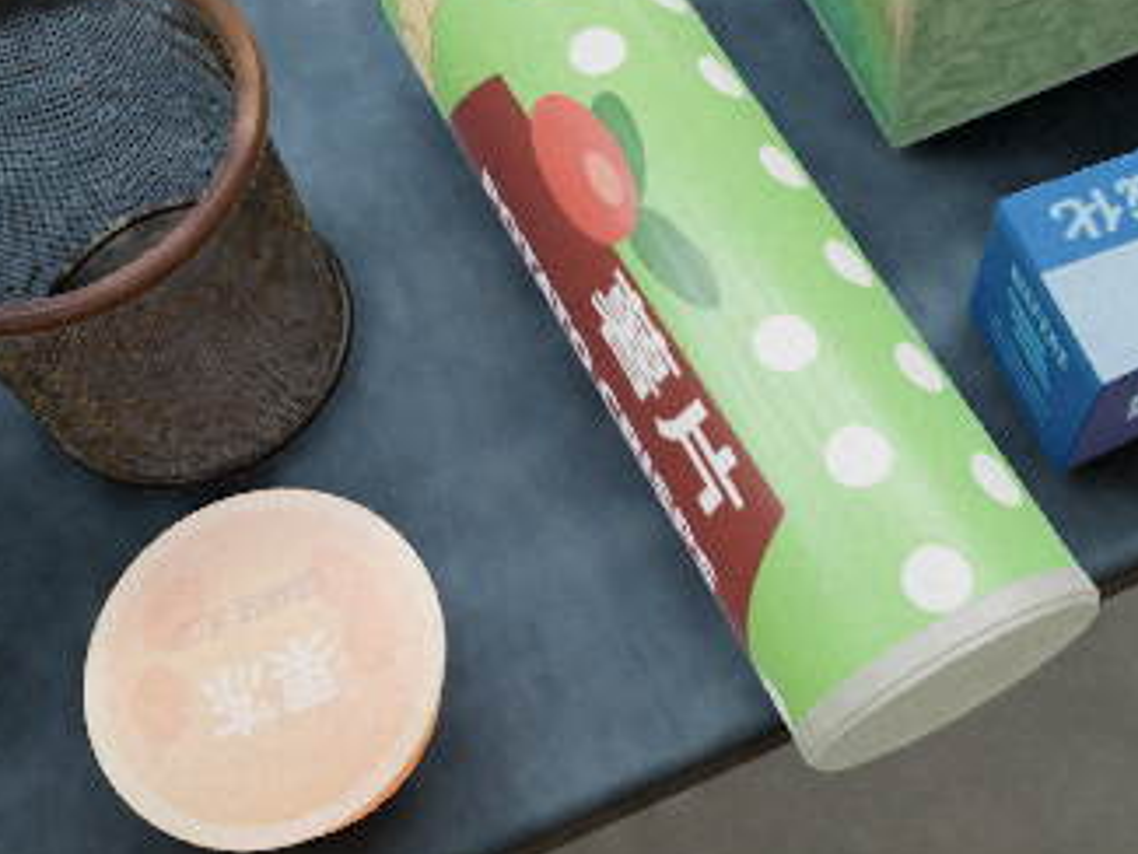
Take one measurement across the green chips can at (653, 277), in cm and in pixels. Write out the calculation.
Actual size ≈ 6.5 cm
Edge pixels: (564, 331), (812, 184)
Size in the image = √((812 − 564)² + (331 − 184)²) = 288 px
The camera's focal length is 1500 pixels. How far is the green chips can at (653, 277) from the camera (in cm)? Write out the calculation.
Depth = focal length × actual size / size in the image = 1500 × 6.5 / 288 = 33.9 cm
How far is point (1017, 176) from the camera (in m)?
0.398
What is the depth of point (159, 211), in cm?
41.6
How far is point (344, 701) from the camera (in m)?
0.308
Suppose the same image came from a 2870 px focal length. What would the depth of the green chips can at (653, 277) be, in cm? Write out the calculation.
Depth = focal length × actual size / size in the image = 2870 × 6.5 / 288 = 64.8 cm
